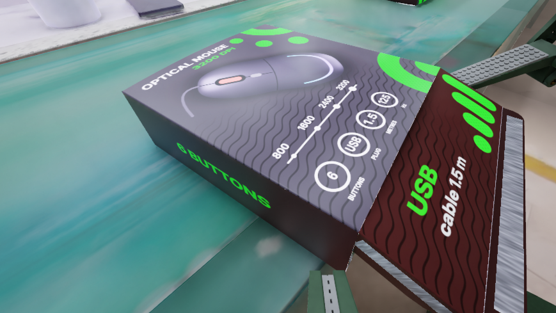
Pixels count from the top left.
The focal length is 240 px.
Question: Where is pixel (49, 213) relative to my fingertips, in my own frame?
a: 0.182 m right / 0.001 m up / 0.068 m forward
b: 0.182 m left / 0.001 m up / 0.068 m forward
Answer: b

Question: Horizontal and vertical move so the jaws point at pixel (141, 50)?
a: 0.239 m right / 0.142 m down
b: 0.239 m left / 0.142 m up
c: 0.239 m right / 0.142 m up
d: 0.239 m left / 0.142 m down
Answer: b

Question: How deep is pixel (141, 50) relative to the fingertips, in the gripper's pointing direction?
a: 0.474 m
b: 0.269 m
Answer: b

